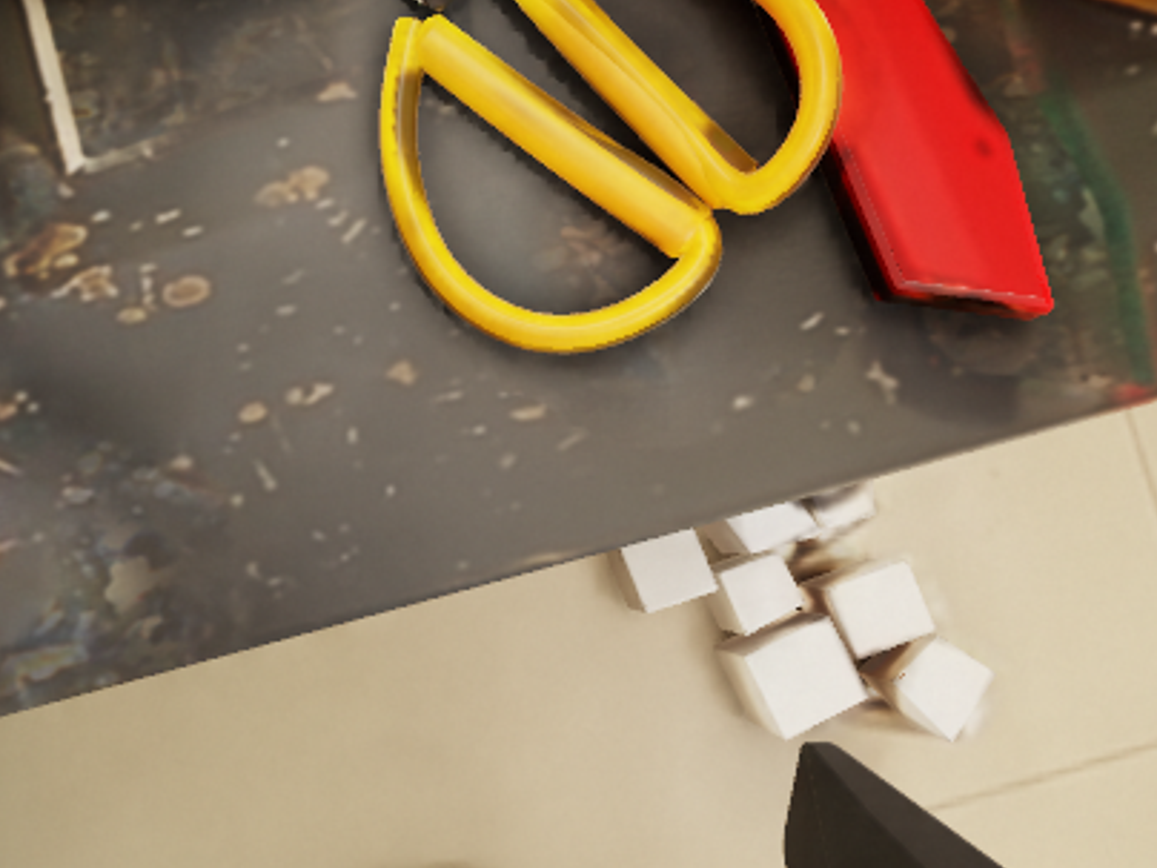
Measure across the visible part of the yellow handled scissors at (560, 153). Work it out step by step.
Physical span: about 9.6 cm
Edge pixels: (381, 153), (824, 153)
Span in the image = 824 - 381 = 443 px
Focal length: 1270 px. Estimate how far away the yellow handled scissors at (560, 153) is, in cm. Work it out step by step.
Depth = focal length * physical span / span in the image = 1270 * 9.6 / 443 = 27.5 cm
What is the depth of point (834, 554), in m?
1.007
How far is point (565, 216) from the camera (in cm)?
29.3
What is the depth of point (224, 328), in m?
0.291
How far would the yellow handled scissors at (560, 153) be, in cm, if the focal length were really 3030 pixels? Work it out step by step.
Depth = focal length * physical span / span in the image = 3030 * 9.6 / 443 = 65.7 cm
